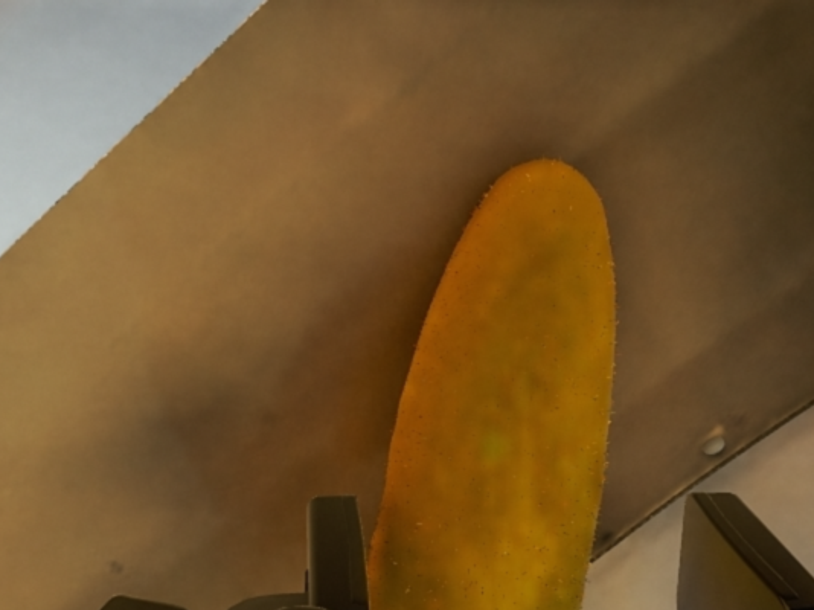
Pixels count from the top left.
Input: From the wrist camera view, how far is the surface at (342, 443) from the fingertips?
Output: 3.1 cm
Input: From the wrist camera view, how far is the surface at (776, 401) from the fingertips?
Output: 6.5 cm
Input: From the wrist camera view, how far is the surface at (741, 217) from the fingertips?
Output: 6.1 cm
